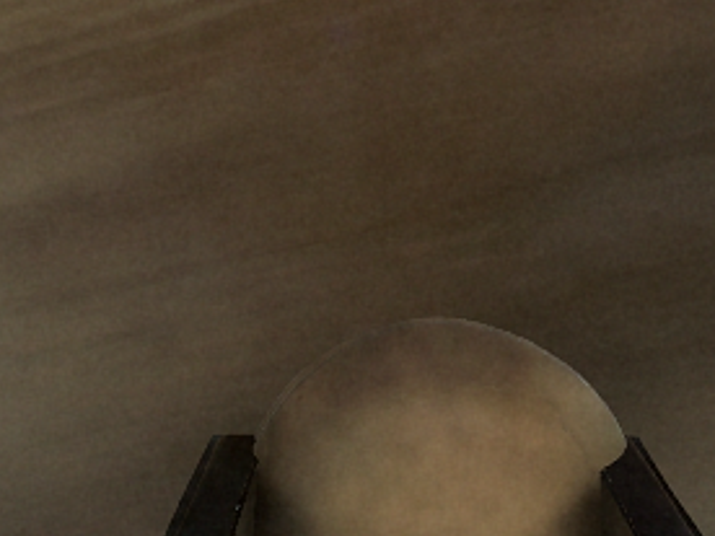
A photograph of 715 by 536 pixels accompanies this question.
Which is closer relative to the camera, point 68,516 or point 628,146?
point 628,146

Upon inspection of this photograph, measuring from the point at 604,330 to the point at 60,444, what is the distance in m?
0.095

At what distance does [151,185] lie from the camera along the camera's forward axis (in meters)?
0.171

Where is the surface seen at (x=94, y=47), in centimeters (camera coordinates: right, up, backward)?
(-4.0, 3.3, -16.4)

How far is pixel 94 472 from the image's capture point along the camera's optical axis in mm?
188

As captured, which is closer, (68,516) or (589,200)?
(589,200)

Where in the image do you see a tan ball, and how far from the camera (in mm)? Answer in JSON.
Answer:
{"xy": [408, 459], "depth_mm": 115}

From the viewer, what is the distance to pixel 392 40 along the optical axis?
0.529 feet

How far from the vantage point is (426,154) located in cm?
16.7

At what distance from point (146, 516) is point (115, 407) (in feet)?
0.071

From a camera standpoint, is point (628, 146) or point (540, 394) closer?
point (540, 394)

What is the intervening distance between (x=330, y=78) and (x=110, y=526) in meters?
0.090

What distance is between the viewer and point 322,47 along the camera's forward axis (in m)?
0.162

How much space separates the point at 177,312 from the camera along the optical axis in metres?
0.177

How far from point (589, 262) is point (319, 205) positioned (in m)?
0.044

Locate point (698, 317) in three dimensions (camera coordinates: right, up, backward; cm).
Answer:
(5.6, -0.8, -17.3)

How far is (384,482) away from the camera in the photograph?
115 millimetres

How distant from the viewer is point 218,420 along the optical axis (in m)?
0.184
